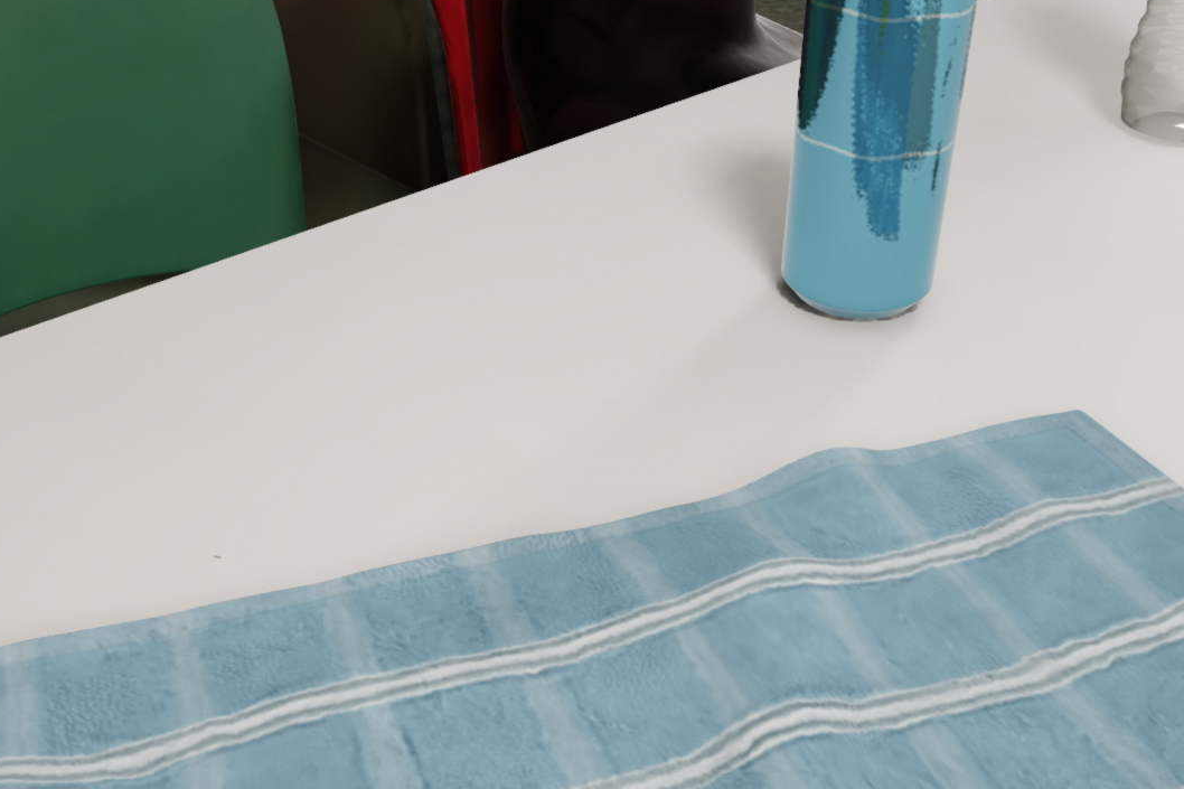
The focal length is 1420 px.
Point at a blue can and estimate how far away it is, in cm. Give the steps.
Pixel: (838, 205)
Edge pixels: (797, 97), (958, 118)
Span in the image = √((958 - 797)² + (118 - 97)²) = 162 px
Physical span ≈ 6.4 cm
Depth = focal length · physical span / span in the image = 1420 · 6.4 / 162 = 56.1 cm
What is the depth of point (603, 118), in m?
1.11
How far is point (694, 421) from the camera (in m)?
0.55
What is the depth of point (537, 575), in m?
0.47
